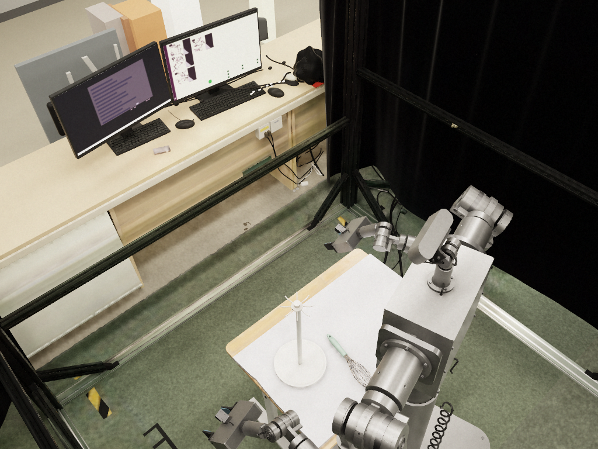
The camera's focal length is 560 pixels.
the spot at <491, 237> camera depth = 1.7 metres
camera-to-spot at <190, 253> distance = 3.5 metres
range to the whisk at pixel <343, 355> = 2.2 metres
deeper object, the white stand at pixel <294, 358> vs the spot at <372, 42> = The spot at <372, 42>
